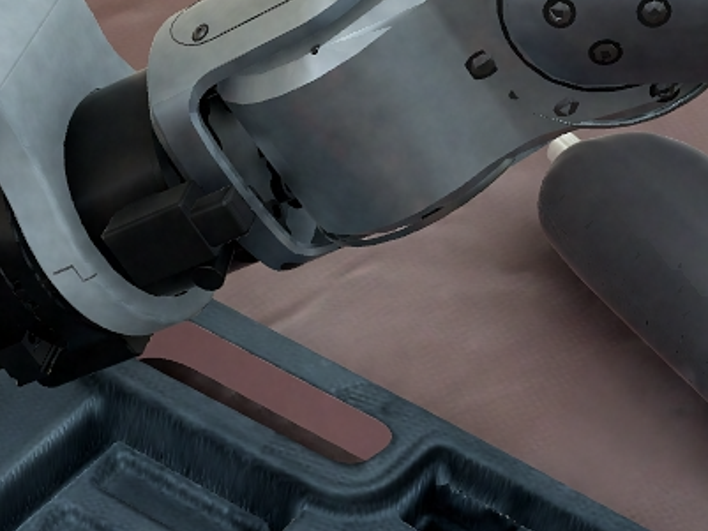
Find the distance between the point at (x=553, y=53) and the camera.
(A) 16 inches (B) 25 inches
A
Find the distance between the point at (x=92, y=34) and the camera.
(A) 18 inches (B) 29 inches
A
Find the distance between the point at (x=338, y=196) and the camera.
(A) 32 inches (B) 64 inches (C) 16 inches
C
Find the distance between the point at (x=452, y=348) and the camera.
(A) 132 inches (B) 23 inches (C) 42 inches (D) 74 inches
B
